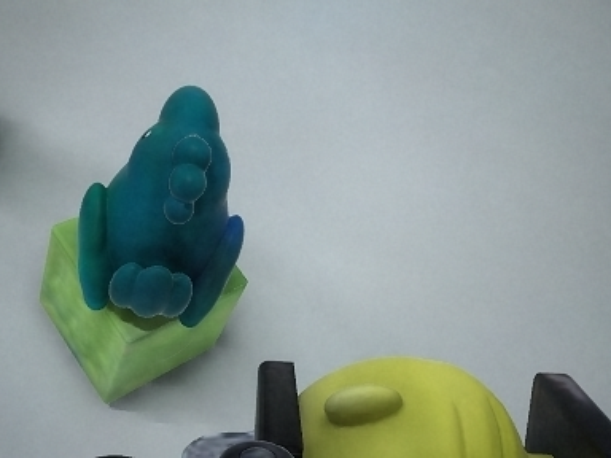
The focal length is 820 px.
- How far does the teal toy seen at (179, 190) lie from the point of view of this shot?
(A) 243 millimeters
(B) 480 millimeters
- (A) 243 millimeters
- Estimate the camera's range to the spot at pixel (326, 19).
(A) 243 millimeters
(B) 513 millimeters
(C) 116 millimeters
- (B) 513 millimeters
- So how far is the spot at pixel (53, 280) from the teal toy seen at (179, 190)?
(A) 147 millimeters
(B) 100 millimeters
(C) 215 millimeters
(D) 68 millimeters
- (B) 100 millimeters
